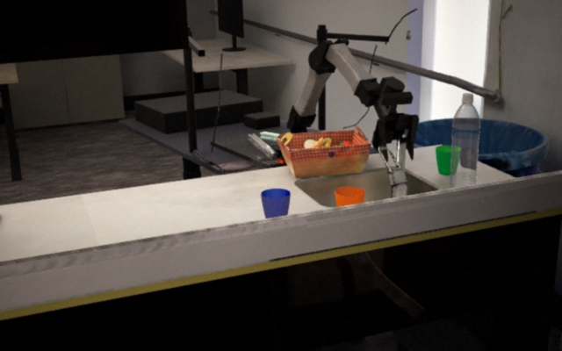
> Distance from camera to the clear water bottle located at column 458, row 175: does it exceed 3 m?
(A) No (B) Yes
(A)
> Distance from camera to the faucet lever handle located at column 399, row 178: does it exceed 4 m?
(A) Yes (B) No
(B)
> Distance from camera to the point at column 513, row 304: does it exceed 1.2 m?
(A) No (B) Yes
(B)
